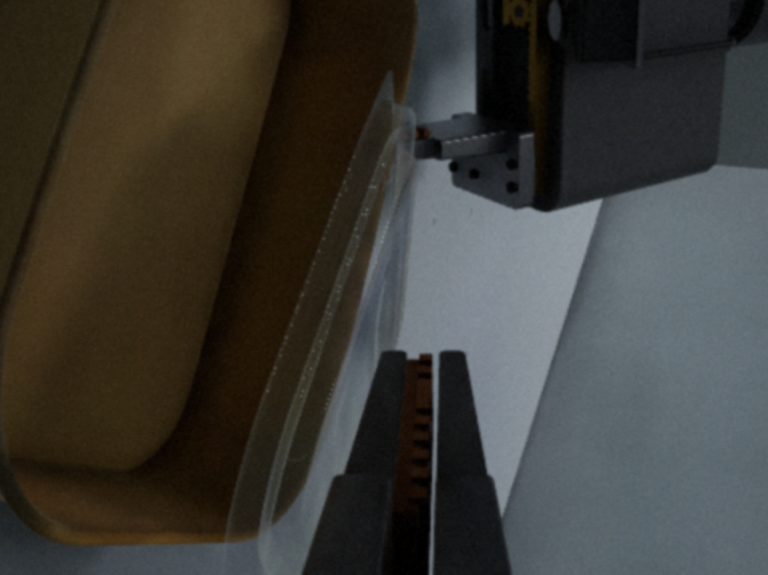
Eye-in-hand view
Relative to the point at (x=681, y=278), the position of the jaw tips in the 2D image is lower.
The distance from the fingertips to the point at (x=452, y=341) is 32.3 centimetres.
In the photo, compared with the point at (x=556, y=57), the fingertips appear lower.
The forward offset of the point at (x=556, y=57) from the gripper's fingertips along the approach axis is 16.5 centimetres.
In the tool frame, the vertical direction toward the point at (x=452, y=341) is down.
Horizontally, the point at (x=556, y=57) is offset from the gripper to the right.
